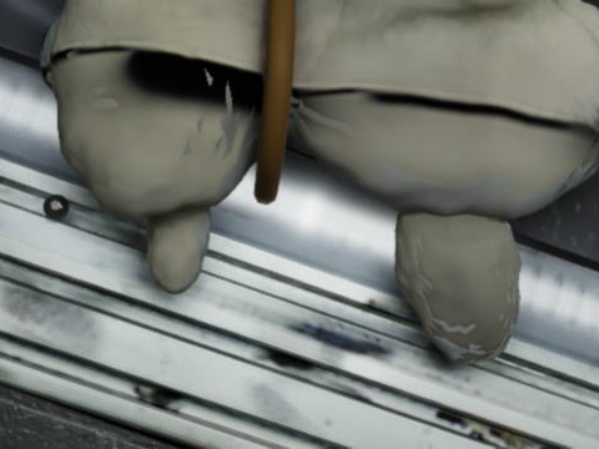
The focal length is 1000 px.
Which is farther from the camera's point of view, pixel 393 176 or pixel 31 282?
pixel 31 282

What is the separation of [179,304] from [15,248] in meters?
0.071

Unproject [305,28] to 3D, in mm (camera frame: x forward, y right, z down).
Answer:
(384, 2, -75)

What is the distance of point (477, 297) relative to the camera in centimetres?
39.5

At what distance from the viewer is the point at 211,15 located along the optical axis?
36.5cm

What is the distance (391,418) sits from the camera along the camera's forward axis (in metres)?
0.427

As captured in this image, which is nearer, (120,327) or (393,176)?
(393,176)

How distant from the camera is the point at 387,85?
0.374m

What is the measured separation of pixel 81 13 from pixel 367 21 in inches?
4.20

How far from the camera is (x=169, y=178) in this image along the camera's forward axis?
0.367 metres

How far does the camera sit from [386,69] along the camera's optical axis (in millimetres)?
374

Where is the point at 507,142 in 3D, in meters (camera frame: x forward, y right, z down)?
(0.378, 0.079, -0.031)

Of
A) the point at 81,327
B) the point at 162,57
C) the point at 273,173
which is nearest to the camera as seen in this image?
the point at 162,57

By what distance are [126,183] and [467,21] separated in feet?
0.471

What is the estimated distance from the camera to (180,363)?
41.9cm

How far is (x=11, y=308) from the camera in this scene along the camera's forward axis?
414 mm

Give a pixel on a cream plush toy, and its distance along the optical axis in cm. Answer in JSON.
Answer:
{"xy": [538, 77], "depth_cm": 38.3}

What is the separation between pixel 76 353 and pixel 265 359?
79 millimetres
